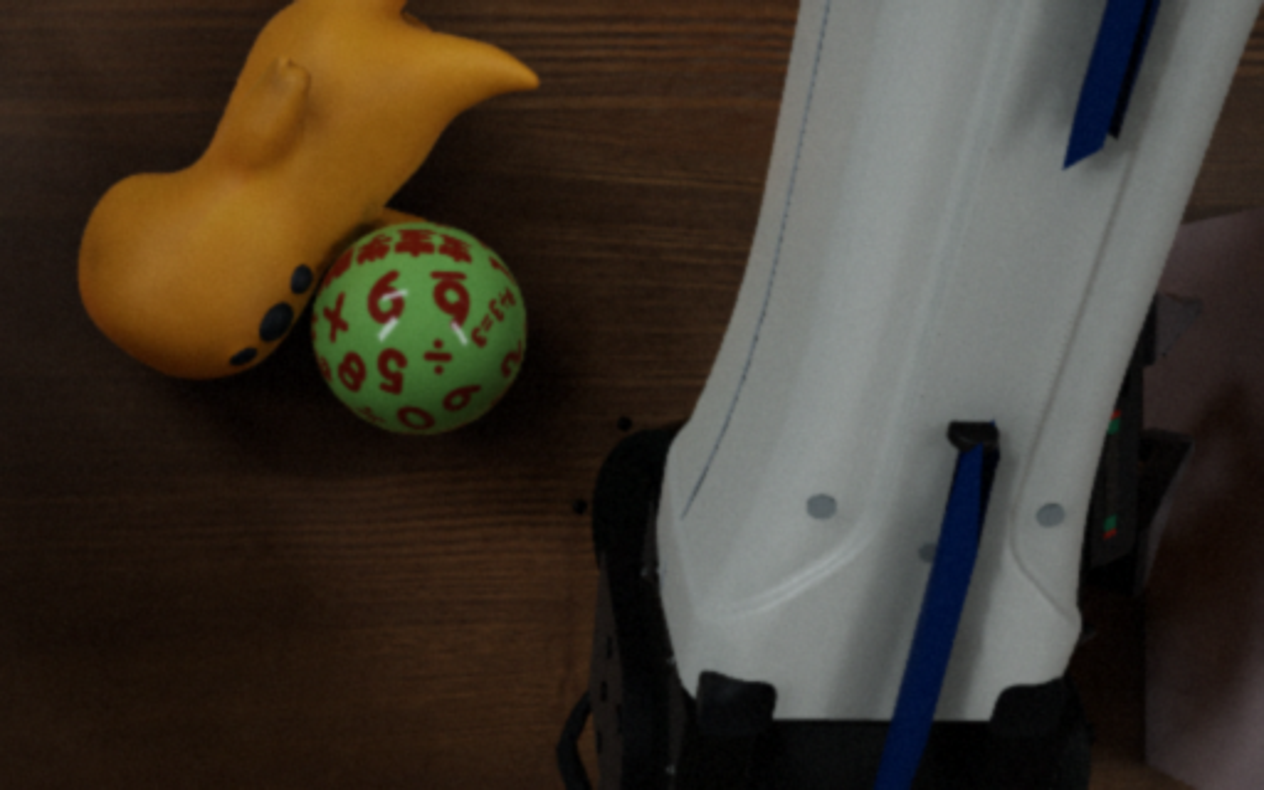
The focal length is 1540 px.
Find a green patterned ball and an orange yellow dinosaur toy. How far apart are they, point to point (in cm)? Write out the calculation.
Green patterned ball: pixel (445, 344), depth ≈ 45.2 cm
Orange yellow dinosaur toy: pixel (277, 164), depth ≈ 44.6 cm
Difference in the image plane ≈ 7.1 cm
Depth difference = 45.2 - 44.6 = 0.6 cm
Distance = √(difference in the image plane² + depth difference²) = √(7.1² + 0.6²) = 7.1 cm
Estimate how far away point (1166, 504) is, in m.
0.427
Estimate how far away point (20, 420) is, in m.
0.497
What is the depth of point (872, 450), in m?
0.214
